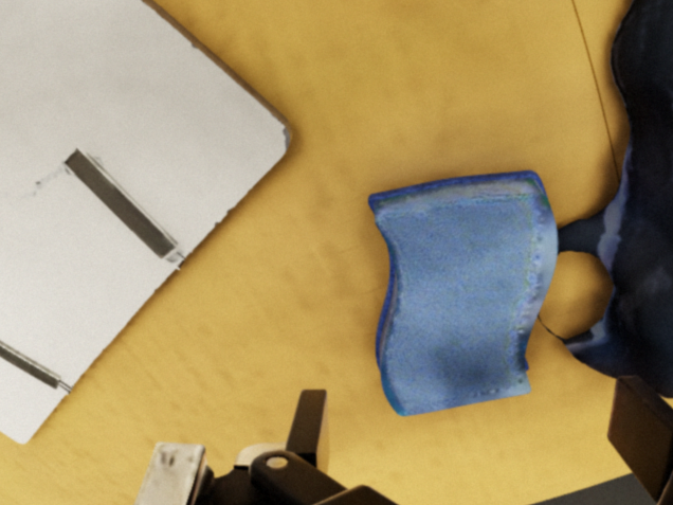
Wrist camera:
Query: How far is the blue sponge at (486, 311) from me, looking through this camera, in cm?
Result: 22.6 centimeters
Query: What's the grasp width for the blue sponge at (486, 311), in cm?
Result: 7.0 centimeters
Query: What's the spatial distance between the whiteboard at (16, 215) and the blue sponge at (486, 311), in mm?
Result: 214 millimeters
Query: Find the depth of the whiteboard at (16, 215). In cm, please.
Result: 22.1 centimeters
